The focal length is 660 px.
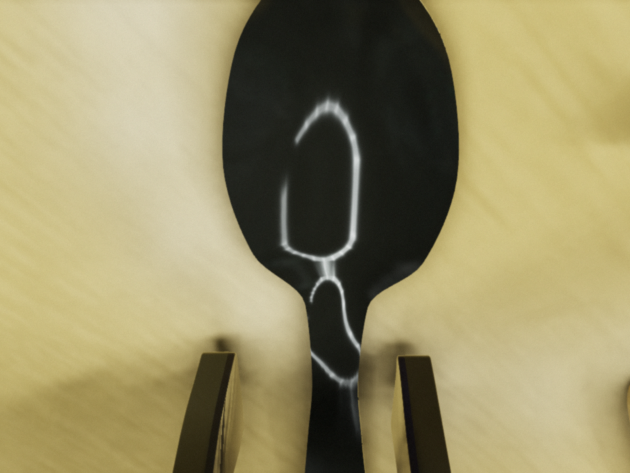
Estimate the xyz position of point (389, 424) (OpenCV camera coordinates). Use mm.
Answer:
(17, 43, 150)

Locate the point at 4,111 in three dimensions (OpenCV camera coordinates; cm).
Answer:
(-5.2, -2.1, 11.2)

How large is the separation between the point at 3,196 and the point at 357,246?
0.065 m

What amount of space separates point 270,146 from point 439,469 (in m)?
0.059

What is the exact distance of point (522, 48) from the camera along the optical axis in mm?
102

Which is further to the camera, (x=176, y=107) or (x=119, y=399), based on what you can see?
(x=119, y=399)

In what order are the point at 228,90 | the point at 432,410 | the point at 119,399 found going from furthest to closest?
the point at 119,399
the point at 432,410
the point at 228,90

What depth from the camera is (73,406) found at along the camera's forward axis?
15.1 centimetres

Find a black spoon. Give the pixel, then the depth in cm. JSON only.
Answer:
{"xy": [321, 106], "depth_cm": 10.6}

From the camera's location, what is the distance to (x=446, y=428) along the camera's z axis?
150mm

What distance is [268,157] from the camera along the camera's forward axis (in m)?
0.108

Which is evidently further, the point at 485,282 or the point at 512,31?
the point at 485,282

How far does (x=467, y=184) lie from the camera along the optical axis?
11.5 cm

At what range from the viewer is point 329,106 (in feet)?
0.348

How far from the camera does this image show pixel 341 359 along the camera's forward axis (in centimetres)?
12.5

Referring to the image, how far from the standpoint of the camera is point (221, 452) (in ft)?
0.384

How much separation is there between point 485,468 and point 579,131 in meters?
0.088

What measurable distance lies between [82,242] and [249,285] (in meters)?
0.033
